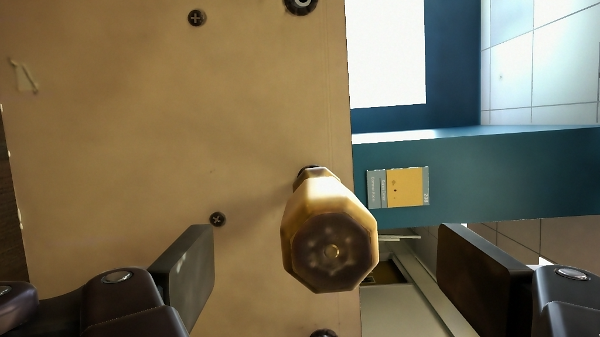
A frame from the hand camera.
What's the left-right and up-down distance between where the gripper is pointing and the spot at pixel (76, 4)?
left by 19.0cm, up by 14.0cm
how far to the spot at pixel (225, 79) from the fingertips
20.0cm
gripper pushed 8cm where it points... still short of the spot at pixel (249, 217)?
yes
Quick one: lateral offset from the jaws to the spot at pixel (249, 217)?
left by 5.3cm
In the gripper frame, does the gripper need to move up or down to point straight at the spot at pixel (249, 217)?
down
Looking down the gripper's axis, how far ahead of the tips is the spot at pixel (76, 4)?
17.0cm
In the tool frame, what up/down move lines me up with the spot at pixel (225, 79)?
up by 8.1cm
